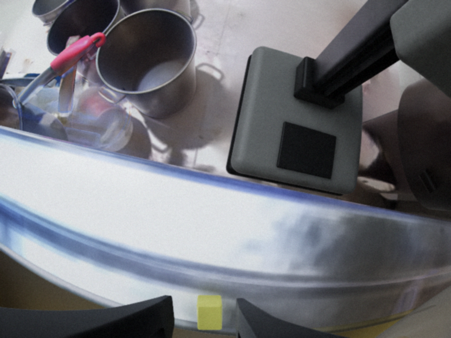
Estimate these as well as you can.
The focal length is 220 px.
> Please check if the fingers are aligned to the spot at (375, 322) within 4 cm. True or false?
False.
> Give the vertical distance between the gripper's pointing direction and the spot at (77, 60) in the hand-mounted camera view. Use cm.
26 cm up.
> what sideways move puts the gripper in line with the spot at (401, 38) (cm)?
24 cm right.
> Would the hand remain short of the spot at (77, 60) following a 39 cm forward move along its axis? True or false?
False.
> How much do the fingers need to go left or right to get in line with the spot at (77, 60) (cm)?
26 cm left.
